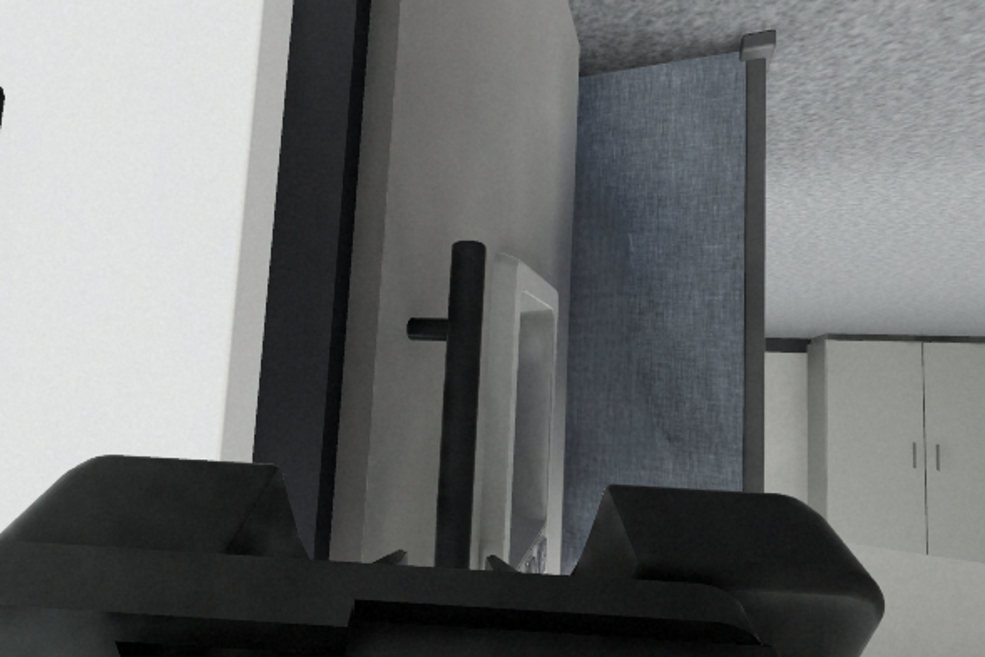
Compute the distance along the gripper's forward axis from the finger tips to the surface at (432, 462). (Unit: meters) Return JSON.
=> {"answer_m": 0.052}
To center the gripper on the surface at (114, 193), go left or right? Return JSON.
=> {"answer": "left"}
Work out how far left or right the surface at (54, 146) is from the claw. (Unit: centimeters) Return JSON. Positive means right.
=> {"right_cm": -8.4}
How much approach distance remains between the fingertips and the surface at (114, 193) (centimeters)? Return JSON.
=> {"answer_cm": 1.5}
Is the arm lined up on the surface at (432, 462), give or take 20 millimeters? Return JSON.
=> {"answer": true}
